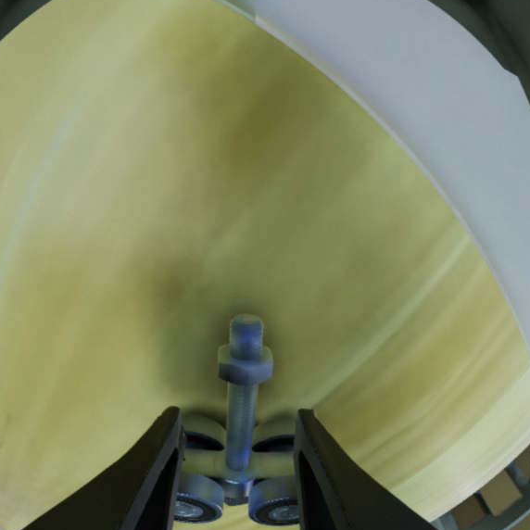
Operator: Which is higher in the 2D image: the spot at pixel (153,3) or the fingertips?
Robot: In the 2D image, the spot at pixel (153,3) appears higher than the fingertips.
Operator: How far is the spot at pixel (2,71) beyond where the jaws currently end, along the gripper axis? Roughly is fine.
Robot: 0.04m ahead.
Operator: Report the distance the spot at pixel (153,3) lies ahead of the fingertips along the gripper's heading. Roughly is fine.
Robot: The spot at pixel (153,3): 0.04m.
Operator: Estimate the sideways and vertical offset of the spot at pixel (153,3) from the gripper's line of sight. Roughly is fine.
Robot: 0.03m left and 0.15m up.
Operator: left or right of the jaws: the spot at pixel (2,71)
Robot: Confirmed: left.
